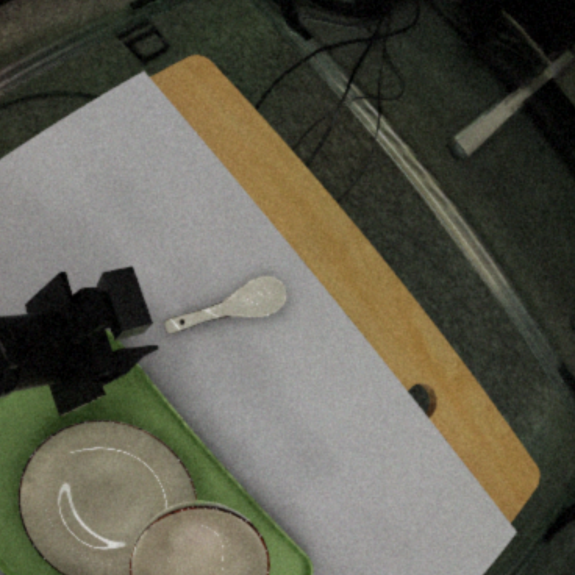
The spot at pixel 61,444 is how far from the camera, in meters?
0.42 m
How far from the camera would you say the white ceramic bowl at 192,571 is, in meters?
0.39 m
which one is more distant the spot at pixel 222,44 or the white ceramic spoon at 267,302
The spot at pixel 222,44
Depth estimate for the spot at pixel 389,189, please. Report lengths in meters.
1.35 m
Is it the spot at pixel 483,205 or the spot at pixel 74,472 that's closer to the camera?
The spot at pixel 74,472
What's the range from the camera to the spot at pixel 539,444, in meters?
1.33 m
